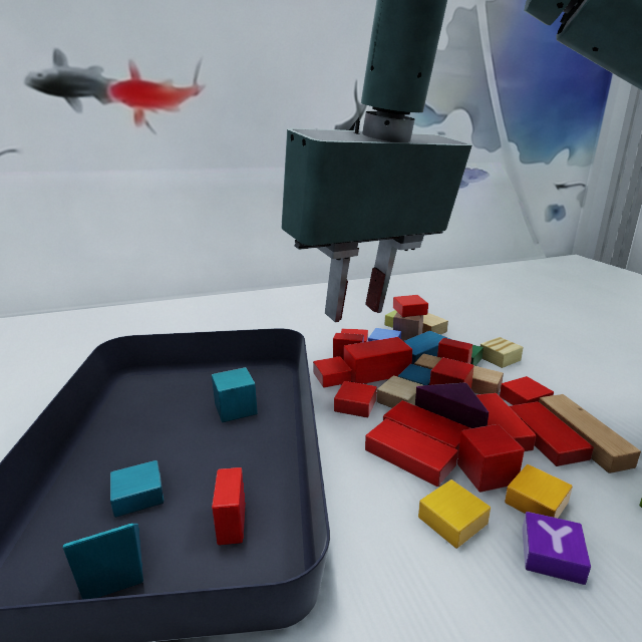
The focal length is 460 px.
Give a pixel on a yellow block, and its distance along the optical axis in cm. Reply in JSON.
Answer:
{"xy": [459, 514], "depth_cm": 26.3}

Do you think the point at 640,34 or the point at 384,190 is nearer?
the point at 640,34

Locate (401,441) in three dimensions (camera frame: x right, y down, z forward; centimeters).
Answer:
(5.7, 8.5, 32.4)

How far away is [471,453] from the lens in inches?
11.81

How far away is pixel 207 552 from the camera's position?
0.256 metres

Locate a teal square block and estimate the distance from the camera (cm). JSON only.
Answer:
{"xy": [142, 496], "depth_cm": 28.1}

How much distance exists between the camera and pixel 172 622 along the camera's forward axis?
20.4cm

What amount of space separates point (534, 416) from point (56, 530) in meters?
0.334

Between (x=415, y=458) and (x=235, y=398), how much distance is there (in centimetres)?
14.6

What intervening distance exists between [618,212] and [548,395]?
1.920 feet

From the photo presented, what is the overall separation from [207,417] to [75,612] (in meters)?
0.187

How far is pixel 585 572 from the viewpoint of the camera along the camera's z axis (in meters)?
0.233

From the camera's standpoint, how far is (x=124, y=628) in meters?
0.204

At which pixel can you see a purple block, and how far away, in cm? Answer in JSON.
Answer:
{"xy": [546, 542], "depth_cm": 24.5}

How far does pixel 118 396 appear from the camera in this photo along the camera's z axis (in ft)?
1.335

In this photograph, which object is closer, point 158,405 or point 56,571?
point 56,571

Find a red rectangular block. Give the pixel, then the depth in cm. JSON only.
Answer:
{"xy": [409, 447], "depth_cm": 31.8}

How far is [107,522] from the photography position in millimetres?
277

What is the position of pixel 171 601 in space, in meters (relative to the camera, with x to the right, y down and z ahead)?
(-0.064, 0.119, 0.196)

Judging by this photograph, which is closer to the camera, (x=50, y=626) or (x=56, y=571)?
(x=50, y=626)

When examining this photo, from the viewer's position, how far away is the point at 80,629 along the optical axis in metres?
0.201
